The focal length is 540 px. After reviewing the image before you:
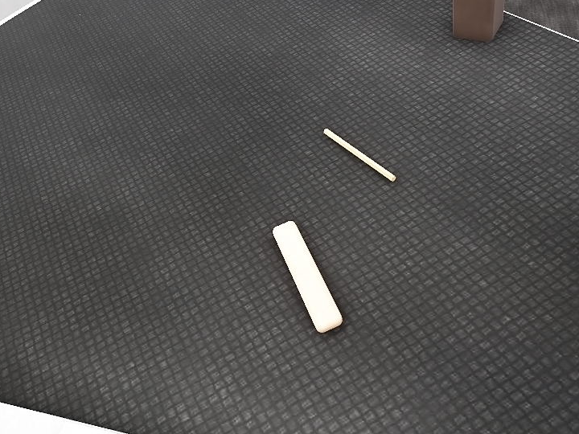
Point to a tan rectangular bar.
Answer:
(290, 239)

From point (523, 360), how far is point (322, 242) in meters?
0.19

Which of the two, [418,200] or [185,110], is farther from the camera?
[185,110]

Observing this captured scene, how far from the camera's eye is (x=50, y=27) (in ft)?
2.86

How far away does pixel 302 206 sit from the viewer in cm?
51.0

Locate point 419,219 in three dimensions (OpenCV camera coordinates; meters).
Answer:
(0.114, 0.002, 0.468)

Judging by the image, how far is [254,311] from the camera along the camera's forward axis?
44.9cm

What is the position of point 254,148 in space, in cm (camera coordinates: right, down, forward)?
(-3.7, -7.3, 57.7)

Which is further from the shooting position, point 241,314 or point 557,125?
point 557,125

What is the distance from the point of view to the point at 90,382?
442 millimetres

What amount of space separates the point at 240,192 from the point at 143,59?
1.037 ft

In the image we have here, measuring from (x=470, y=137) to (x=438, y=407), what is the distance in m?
0.27

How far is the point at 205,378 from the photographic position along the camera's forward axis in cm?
42.0

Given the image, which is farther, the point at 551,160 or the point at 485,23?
the point at 485,23

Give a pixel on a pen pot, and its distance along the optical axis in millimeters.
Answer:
(479, 4), 571 millimeters

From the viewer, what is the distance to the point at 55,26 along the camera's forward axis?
0.87 metres

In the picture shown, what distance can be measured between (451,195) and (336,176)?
11.1 cm

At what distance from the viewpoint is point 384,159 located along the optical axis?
0.52 metres

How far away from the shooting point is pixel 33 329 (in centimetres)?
49.1
